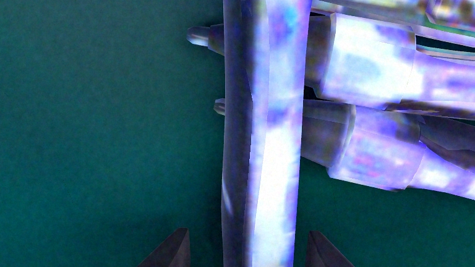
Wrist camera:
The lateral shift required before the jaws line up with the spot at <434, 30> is 4.1 centimetres to the right.
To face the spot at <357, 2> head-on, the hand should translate 2.5 centimetres to the right and 6.4 centimetres up.
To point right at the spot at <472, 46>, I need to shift 5.1 centimetres to the right and 5.6 centimetres up.
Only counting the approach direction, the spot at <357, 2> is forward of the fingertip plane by 1.5 centimetres.
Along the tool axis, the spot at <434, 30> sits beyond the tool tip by 0.7 centimetres.
